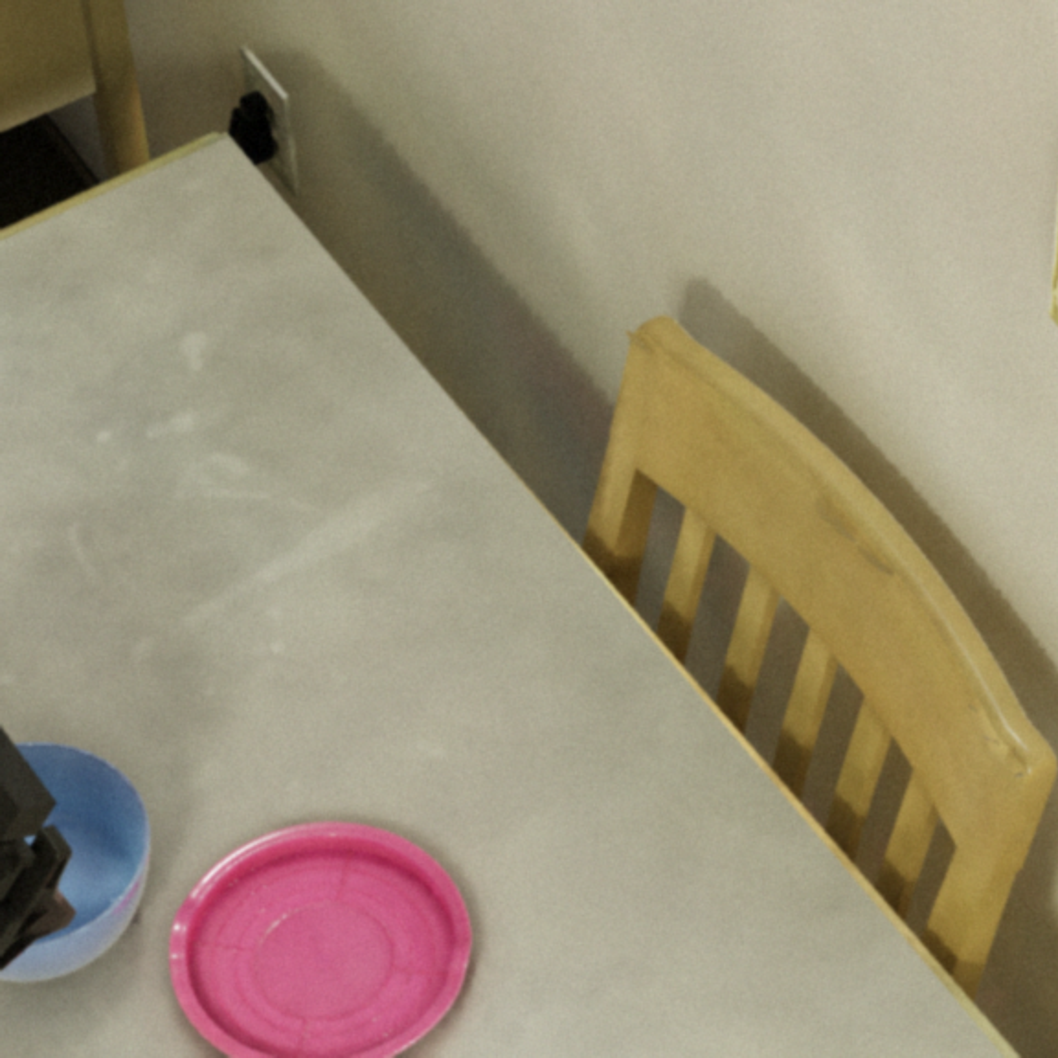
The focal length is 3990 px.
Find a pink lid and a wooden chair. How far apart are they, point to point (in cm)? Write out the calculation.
Pink lid: at (243, 963), depth ~ 234.0 cm
Wooden chair: at (717, 428), depth ~ 245.2 cm
Gap in the image plane ~ 42.1 cm
Depth gap = 245.2 - 234.0 = 11.2 cm
Total distance = sqrt(gap in the image plane**2 + depth gap**2) = sqrt(42.1**2 + 11.2**2) = 43.6 cm
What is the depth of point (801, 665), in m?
2.467
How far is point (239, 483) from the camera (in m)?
2.580
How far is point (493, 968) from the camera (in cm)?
233.6
